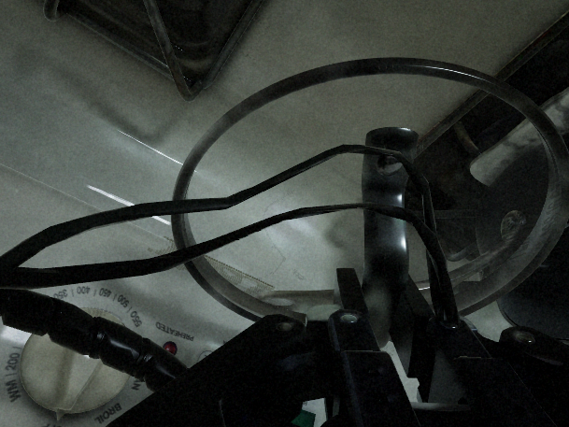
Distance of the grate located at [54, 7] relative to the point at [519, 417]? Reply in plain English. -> Best guess: 31.9 cm.
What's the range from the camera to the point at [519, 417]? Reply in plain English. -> The point at [519, 417] sits about 8.0 cm away.
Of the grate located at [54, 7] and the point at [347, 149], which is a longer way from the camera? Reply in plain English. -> My answer is the grate located at [54, 7].
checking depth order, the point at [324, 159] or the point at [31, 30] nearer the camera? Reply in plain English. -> the point at [324, 159]
